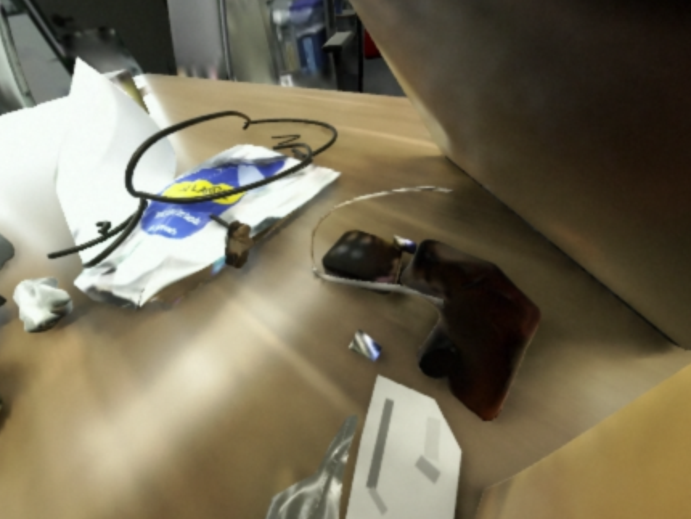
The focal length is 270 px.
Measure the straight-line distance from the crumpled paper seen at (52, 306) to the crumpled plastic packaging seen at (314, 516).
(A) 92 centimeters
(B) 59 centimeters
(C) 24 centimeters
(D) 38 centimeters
(C)
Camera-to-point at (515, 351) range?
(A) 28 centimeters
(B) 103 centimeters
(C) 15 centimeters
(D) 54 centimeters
(C)
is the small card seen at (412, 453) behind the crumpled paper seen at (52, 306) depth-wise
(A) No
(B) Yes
(A)
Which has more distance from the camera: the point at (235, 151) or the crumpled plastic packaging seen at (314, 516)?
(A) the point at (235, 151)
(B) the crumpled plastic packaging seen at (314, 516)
(A)
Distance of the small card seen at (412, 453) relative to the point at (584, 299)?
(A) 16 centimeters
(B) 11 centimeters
(A)
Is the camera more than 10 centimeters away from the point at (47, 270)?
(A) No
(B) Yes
(B)
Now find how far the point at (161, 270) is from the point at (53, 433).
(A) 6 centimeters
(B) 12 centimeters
(B)
